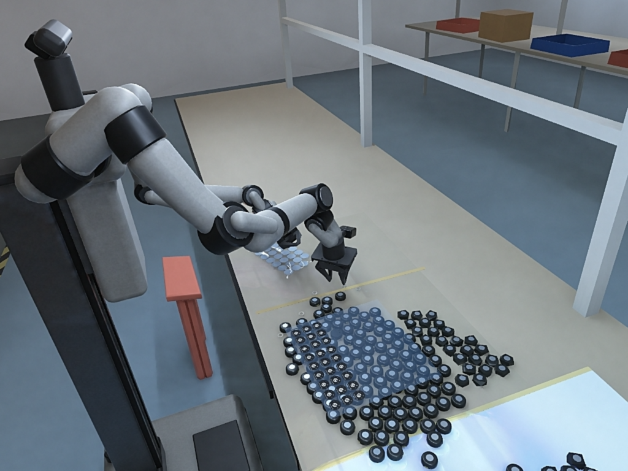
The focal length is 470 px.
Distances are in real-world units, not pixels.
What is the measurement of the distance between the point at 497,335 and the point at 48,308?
39.70 inches

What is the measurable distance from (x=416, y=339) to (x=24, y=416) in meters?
1.717

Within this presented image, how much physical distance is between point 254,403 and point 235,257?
0.746 meters

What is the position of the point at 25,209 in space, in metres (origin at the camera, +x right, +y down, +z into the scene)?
(-0.553, -0.050, 0.898)

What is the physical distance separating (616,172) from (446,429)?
0.624 m

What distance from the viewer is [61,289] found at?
999 millimetres

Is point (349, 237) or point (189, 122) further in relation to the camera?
point (189, 122)

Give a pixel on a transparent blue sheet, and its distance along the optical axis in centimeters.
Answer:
(367, 355), 105.5 centimeters

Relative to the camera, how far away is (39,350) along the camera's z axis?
2253 mm

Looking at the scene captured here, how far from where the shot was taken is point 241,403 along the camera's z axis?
5.504ft

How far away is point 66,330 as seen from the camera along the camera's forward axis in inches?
41.22

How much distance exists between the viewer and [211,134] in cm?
252.2

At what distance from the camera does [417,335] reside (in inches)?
43.79

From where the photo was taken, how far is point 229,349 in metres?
2.167

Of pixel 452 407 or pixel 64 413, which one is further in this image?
pixel 64 413

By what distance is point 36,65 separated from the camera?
32.59 inches

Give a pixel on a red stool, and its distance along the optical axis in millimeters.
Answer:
(176, 286), 1820 millimeters

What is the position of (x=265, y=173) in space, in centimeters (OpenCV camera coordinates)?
(-20.8, -26.8, 202.2)

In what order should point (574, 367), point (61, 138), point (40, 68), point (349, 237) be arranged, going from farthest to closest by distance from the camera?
point (349, 237) → point (574, 367) → point (40, 68) → point (61, 138)
